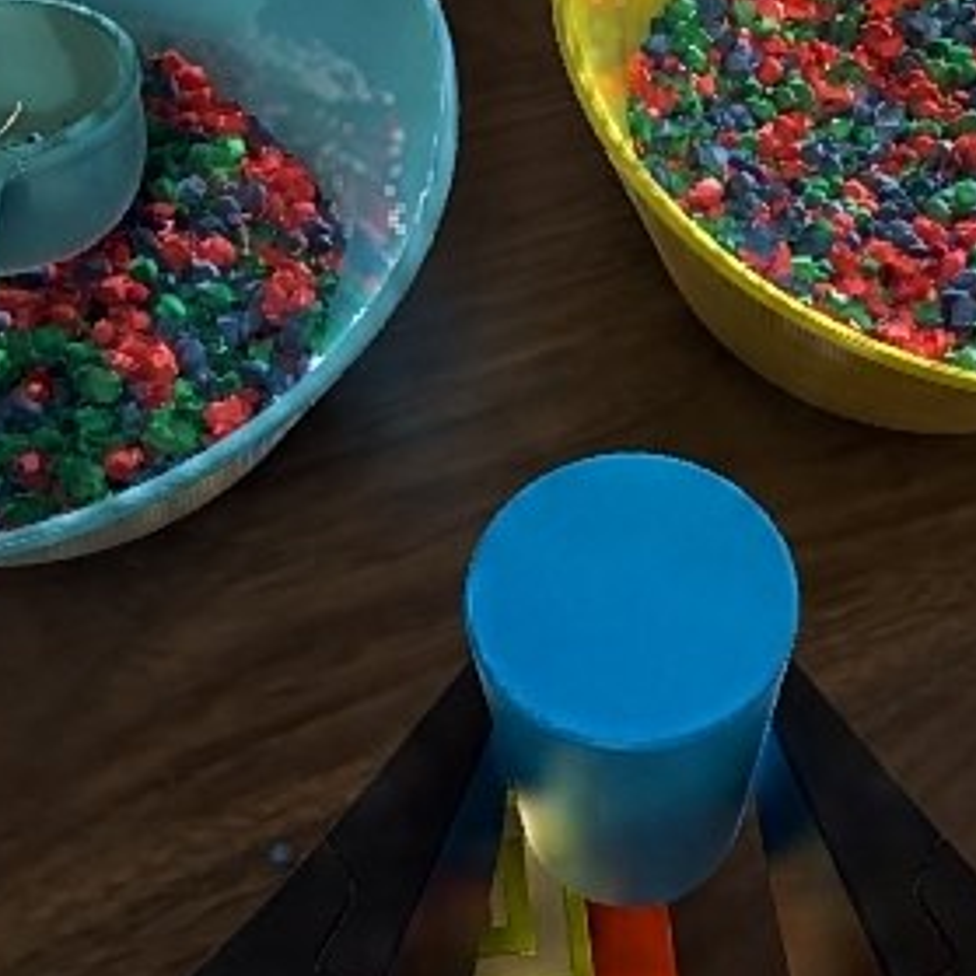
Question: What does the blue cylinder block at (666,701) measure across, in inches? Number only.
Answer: 1.0

